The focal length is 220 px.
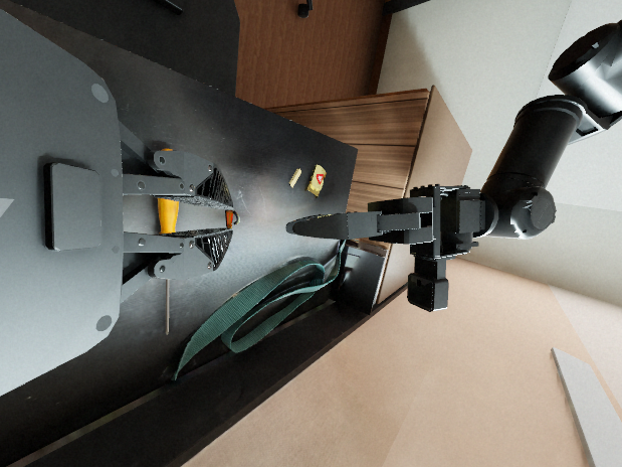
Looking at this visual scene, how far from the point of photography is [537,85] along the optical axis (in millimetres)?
1114

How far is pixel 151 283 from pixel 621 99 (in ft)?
2.30

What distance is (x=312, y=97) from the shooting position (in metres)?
1.31

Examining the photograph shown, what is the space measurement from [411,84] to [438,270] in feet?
5.55

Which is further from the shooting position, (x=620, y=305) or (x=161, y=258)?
(x=620, y=305)

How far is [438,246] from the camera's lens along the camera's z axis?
0.960 feet

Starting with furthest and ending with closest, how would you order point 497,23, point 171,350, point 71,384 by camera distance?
1. point 497,23
2. point 171,350
3. point 71,384

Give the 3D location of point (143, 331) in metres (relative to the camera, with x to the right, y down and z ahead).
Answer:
(-0.205, 0.120, 0.269)

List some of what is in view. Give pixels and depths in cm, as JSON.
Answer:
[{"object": "green webbing belt", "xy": [231, 323], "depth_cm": 34.6}]

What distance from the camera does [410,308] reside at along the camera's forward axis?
0.67m

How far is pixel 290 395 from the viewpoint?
0.35m

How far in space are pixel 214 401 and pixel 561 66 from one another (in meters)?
0.71

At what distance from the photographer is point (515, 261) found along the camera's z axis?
1228 mm

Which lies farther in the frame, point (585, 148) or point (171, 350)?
point (585, 148)

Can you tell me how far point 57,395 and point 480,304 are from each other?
1032 mm

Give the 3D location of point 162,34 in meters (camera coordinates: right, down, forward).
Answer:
(-0.370, -0.494, 0.544)

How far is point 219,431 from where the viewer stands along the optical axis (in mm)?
276

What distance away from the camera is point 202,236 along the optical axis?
0.449ft
